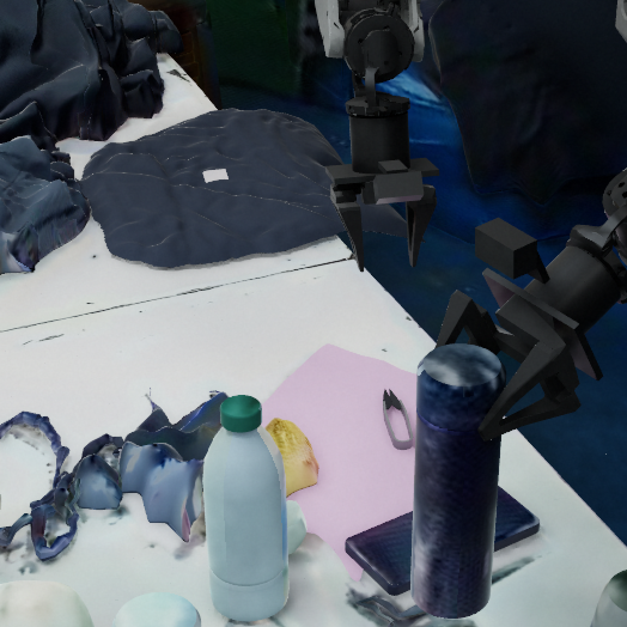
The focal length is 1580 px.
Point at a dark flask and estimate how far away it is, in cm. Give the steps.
Position in the image: (463, 566)
Endpoints: (414, 479), (497, 482)
Apparent span = √((497 - 414)² + (482 - 479)²) = 83 px
Physical span ≈ 6.4 cm
Distance = focal length · physical span / apparent span = 1580 · 6.4 / 83 = 121.8 cm
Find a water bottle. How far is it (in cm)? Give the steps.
Position in the image: (239, 495)
Endpoints: (205, 526), (287, 521)
Apparent span = √((287 - 205)² + (526 - 521)²) = 82 px
Physical span ≈ 6.8 cm
Distance = focal length · physical span / apparent span = 1580 · 6.8 / 82 = 131.0 cm
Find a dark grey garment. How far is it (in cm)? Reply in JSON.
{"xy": [184, 186], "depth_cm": 203.1}
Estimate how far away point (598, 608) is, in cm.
114.8
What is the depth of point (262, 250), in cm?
191.8
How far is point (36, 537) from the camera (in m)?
1.439
